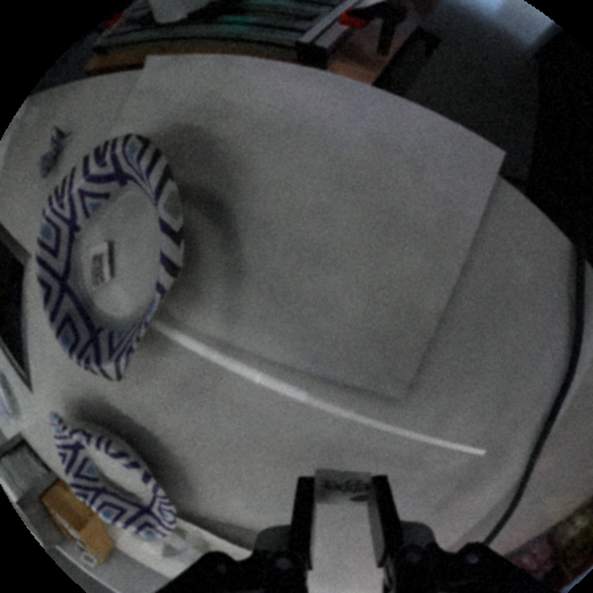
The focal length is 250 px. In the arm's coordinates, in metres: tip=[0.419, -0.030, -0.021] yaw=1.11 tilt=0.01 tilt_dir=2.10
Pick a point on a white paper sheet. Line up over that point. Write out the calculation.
White paper sheet: at (282, 264)
Where the gripper would land: (336, 419)
Error right in the image ≈ -0.031 m
Error up in the image ≈ 0.096 m
Image right, in the arm's axes = (cos(yaw), sin(yaw)) = (cos(1.11), sin(1.11)) = (0.445, 0.896)
Image up, in the arm's axes = (-sin(yaw), cos(yaw)) = (-0.896, 0.445)
Move = error right × image right + error up × image up = -0.031 × (0.445, 0.896) + 0.096 × (-0.896, 0.445) = (-0.100, 0.015) m
Target = tip + move = (0.419, -0.030) + (-0.100, 0.015) = (0.319, -0.015) m
Length of the move = √((-0.100)² + 0.015²) = 0.101 m
Lined up before the move (within 0.02 m)? 0.101 ≥ 0.02, so no
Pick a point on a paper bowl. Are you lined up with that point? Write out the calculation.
Paper bowl: at (129, 216)
Where the gripper would land: (336, 419)
Error right in the image ≈ -0.139 m
Error up in the image ≈ 0.135 m
Image right, in the arm's axes = (cos(yaw), sin(yaw)) = (cos(1.11), sin(1.11)) = (0.445, 0.896)
Image up, in the arm's axes = (-sin(yaw), cos(yaw)) = (-0.896, 0.445)
Move = error right × image right + error up × image up = -0.139 × (0.445, 0.896) + 0.135 × (-0.896, 0.445) = (-0.183, -0.064) m
Target = tip + move = (0.419, -0.030) + (-0.183, -0.064) = (0.236, -0.094) m
Length of the move = √((-0.183)² + (-0.064)²) = 0.194 m
Lined up (within 0.02 m)? 0.194 ≥ 0.02, so no
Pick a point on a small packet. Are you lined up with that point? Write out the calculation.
Small packet: at (101, 260)
Where the gripper would land: (336, 419)
Error right in the image ≈ -0.163 m
Error up in the image ≈ 0.108 m
Image right, in the arm's axes = (cos(yaw), sin(yaw)) = (cos(1.11), sin(1.11)) = (0.445, 0.896)
Image up, in the arm's axes = (-sin(yaw), cos(yaw)) = (-0.896, 0.445)
Move = error right × image right + error up × image up = -0.163 × (0.445, 0.896) + 0.108 × (-0.896, 0.445) = (-0.169, -0.098) m
Target = tip + move = (0.419, -0.030) + (-0.169, -0.098) = (0.250, -0.128) m
Length of the move = √((-0.169)² + (-0.098)²) = 0.195 m
Lined up (within 0.02 m)? 0.195 ≥ 0.02, so no
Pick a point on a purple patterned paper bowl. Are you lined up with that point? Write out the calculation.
Purple patterned paper bowl: at (130, 491)
Where the gripper would land: (336, 419)
Error right in the image ≈ -0.215 m
Error up in the image ≈ -0.122 m
Image right, in the arm's axes = (cos(yaw), sin(yaw)) = (cos(1.11), sin(1.11)) = (0.445, 0.896)
Image up, in the arm's axes = (-sin(yaw), cos(yaw)) = (-0.896, 0.445)
Move = error right × image right + error up × image up = -0.215 × (0.445, 0.896) + (-0.122) × (-0.896, 0.445) = (0.014, -0.247) m
Target = tip + move = (0.419, -0.030) + (0.014, -0.247) = (0.433, -0.277) m
Length of the move = √(0.014² + (-0.247)²) = 0.247 m
Lined up (within 0.02 m)? 0.247 ≥ 0.02, so no
